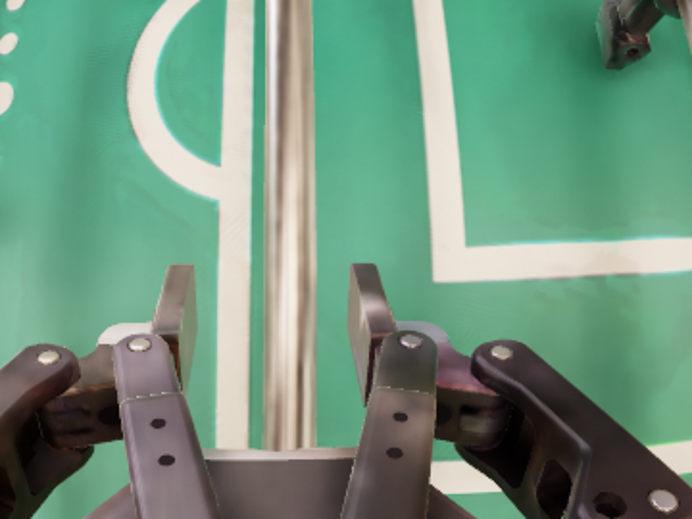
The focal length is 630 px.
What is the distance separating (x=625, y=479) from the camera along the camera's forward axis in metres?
0.09

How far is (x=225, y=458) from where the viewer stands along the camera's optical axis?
101 millimetres

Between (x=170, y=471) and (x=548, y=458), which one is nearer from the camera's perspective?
(x=170, y=471)

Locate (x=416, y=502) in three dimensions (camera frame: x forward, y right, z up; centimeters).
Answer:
(8.5, 1.1, -3.4)

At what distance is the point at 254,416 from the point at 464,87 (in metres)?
0.17

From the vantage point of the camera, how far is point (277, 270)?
0.593 ft

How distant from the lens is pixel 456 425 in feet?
0.43

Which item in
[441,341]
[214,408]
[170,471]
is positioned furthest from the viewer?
[214,408]

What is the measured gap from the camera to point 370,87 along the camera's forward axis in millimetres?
275

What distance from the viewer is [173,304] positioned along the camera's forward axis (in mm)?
143

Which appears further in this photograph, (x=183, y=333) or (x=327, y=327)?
(x=327, y=327)

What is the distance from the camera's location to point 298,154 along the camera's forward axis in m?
0.19

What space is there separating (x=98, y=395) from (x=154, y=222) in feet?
0.54

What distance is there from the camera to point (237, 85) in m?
0.28

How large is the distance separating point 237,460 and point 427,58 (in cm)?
22.2

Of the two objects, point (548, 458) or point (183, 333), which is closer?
point (548, 458)

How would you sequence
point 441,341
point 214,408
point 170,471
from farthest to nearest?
point 214,408 > point 441,341 > point 170,471

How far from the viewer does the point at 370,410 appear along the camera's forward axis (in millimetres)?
104

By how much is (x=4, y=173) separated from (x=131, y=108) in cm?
7.6

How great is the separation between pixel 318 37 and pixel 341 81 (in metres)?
0.03

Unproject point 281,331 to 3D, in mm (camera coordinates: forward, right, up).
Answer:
(177, -18, -21)

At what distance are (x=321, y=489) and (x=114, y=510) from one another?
32mm

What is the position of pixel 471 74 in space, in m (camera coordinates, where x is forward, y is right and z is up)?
(0.273, 0.058, 0.083)
